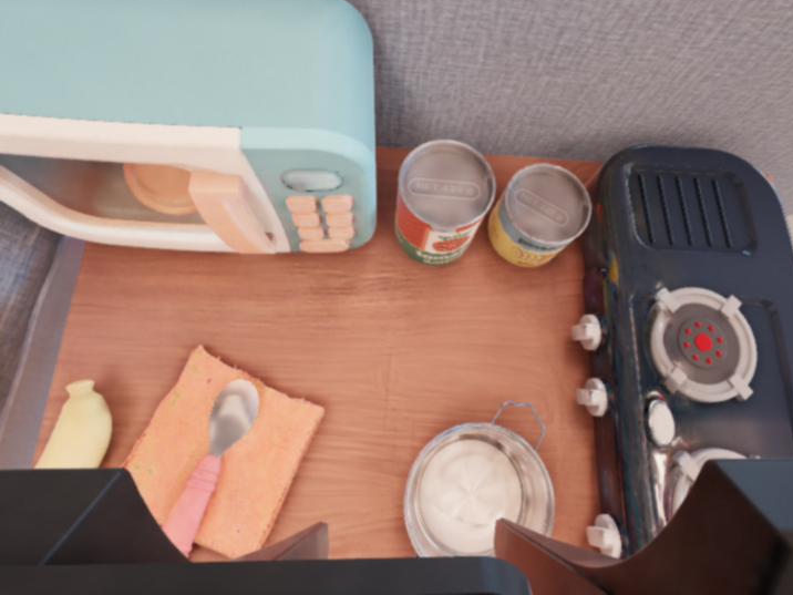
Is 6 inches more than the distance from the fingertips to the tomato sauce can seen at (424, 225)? no
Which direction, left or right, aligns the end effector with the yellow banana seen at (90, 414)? left
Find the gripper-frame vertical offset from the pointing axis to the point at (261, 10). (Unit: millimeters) 173 millimeters up
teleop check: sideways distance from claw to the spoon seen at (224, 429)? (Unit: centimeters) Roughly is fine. 13 centimeters left
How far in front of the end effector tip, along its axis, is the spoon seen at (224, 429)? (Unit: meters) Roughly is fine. 0.15 meters
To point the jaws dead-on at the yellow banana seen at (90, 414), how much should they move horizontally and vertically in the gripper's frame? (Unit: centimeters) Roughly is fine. 20 centimeters left, 6 centimeters down
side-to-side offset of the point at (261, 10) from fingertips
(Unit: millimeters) 76 millimeters left
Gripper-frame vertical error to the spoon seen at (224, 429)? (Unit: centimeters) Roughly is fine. 8 centimeters down
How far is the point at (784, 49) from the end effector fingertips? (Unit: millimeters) 365 millimeters
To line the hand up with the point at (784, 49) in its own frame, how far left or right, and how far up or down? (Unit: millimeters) 248 millimeters right, 160 millimeters up
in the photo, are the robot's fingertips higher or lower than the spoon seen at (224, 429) lower
